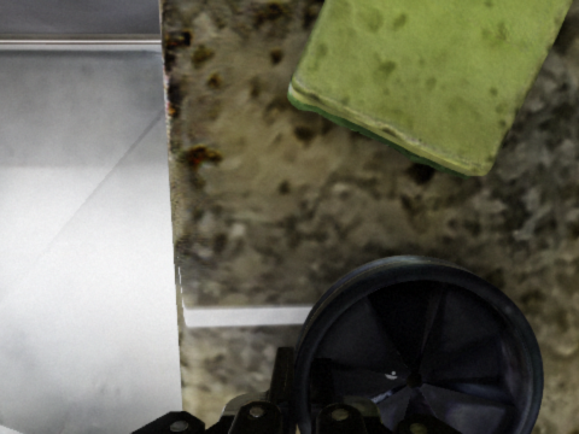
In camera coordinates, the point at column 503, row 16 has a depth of 120 mm.
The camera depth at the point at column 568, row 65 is 140 mm.
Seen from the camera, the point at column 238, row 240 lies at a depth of 153 mm.
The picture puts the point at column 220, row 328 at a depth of 158 mm.
